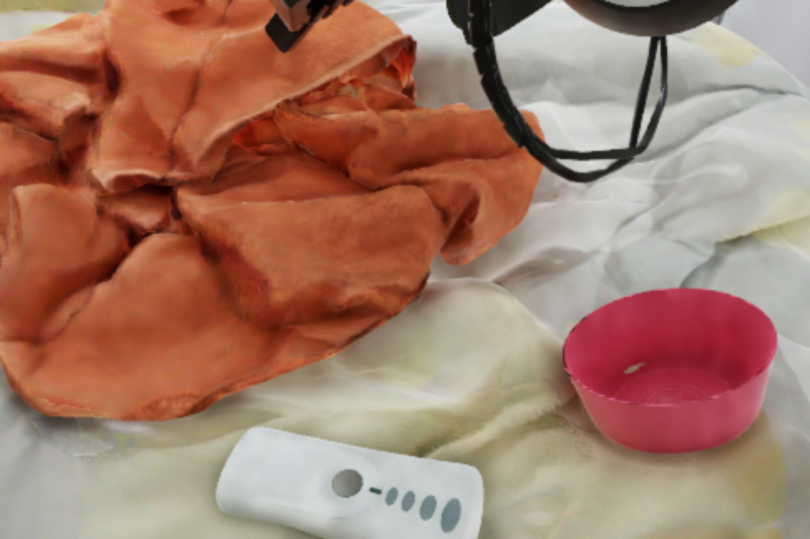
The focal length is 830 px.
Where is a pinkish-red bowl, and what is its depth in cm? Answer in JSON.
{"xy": [696, 339], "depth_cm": 52.8}
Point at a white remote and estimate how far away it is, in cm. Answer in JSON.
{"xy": [407, 495], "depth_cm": 39.9}
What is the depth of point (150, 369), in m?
0.501
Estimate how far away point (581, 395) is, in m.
0.474
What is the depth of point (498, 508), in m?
0.439
